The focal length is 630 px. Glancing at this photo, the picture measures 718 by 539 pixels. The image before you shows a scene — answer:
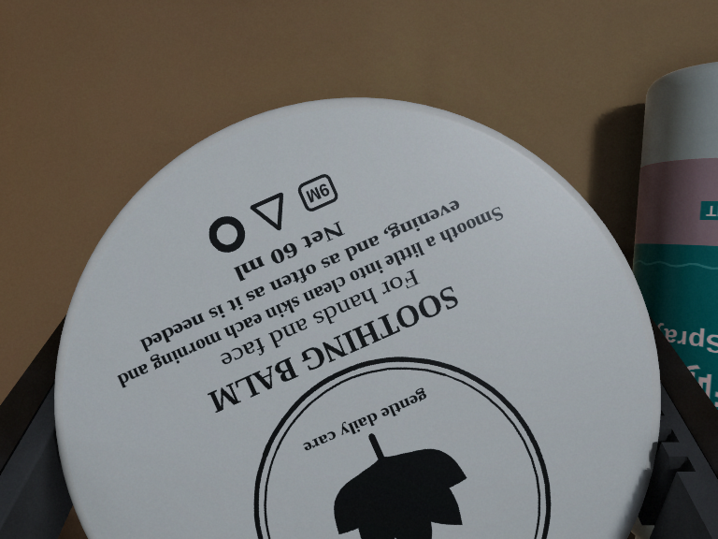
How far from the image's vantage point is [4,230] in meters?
0.153

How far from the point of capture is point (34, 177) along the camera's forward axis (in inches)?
6.01

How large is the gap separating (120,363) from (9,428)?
0.58 inches

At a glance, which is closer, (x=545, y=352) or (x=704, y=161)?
(x=545, y=352)

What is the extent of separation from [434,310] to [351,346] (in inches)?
0.40

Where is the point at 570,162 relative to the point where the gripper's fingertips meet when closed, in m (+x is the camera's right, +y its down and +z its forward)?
(0.052, -0.034, 0.054)

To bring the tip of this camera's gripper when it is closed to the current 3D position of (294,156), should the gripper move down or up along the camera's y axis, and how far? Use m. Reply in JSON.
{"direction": "up", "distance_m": 0.021}

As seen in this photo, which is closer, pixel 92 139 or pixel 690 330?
pixel 690 330

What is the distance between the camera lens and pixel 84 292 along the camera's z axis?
7.0 centimetres

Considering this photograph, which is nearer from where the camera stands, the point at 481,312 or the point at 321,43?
the point at 481,312

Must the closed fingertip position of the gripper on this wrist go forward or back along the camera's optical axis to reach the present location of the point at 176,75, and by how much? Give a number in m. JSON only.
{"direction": "forward", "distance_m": 0.054}

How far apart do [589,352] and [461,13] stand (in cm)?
10.8

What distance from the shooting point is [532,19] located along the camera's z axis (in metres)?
0.151

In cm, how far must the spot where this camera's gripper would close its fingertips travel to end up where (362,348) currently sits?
2.7

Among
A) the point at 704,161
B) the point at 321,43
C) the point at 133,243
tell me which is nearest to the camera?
the point at 133,243

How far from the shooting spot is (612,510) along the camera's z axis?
7.1cm

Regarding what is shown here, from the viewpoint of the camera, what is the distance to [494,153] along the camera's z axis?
7.0 centimetres

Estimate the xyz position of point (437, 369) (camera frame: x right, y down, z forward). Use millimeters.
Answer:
(9, 11, 70)

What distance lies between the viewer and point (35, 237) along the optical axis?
0.503ft

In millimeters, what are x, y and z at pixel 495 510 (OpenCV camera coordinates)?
(15, 27, 71)

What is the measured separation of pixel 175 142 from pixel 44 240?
0.040 meters

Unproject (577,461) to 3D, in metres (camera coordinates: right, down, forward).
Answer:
(0.025, 0.022, 0.071)

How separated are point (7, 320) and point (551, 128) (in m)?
0.141

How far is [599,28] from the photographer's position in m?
0.151

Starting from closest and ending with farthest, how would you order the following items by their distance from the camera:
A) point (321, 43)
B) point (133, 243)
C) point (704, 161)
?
1. point (133, 243)
2. point (704, 161)
3. point (321, 43)

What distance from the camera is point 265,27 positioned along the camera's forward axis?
0.151 metres
